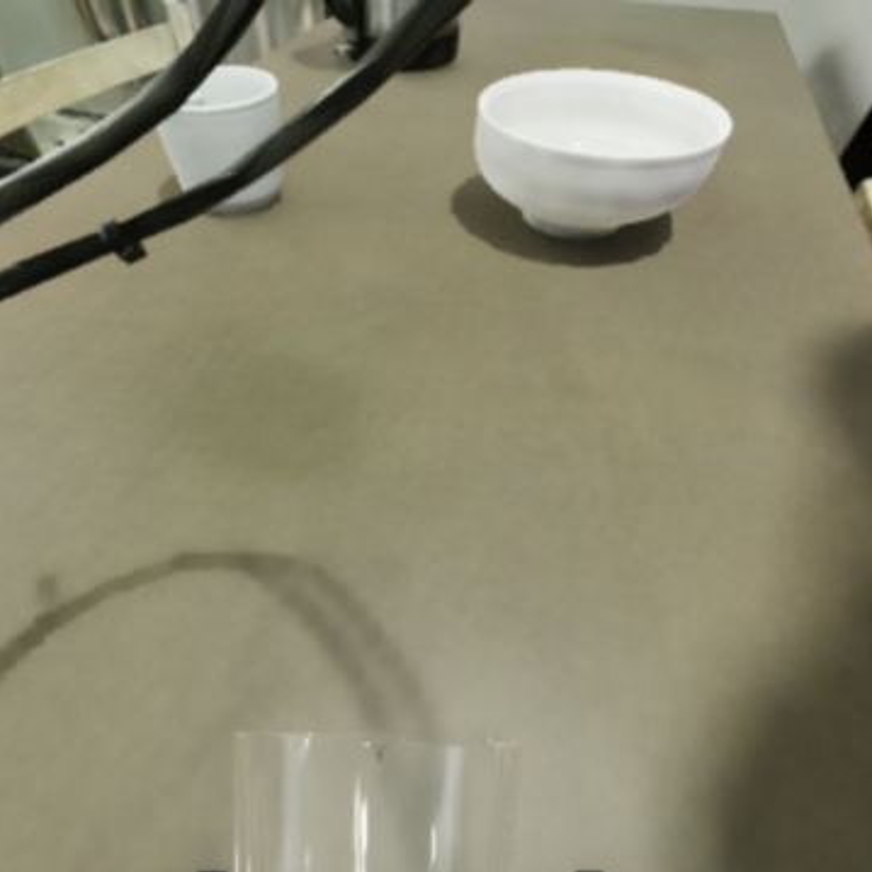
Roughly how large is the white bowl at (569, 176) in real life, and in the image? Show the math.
Actual size ≈ 14.7 cm
Edges: (476, 155), (718, 155)
Size in the image = 718 − 476 = 242 px
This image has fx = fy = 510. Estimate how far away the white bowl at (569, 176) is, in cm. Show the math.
Distance = focal length × actual size / size in the image = 510 × 14.7 / 242 = 31.0 cm
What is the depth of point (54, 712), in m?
0.177
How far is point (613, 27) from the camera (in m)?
0.735
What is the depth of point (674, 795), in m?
0.163
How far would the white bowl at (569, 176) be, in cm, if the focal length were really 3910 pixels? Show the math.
Distance = focal length × actual size / size in the image = 3910 × 14.7 / 242 = 237.5 cm
